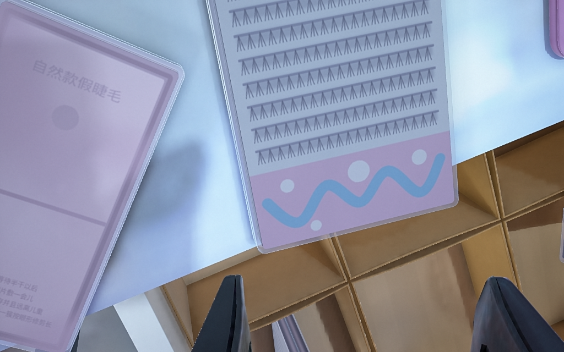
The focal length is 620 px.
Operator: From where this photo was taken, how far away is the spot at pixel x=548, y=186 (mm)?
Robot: About 430 mm
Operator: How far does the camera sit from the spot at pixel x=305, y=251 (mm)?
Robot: About 456 mm
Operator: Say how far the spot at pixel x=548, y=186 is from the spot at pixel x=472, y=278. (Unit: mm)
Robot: About 122 mm
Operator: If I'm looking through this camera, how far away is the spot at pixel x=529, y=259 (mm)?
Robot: About 531 mm
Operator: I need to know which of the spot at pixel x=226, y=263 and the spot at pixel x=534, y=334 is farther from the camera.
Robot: The spot at pixel x=226, y=263
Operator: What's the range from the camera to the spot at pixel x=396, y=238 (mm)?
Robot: About 431 mm
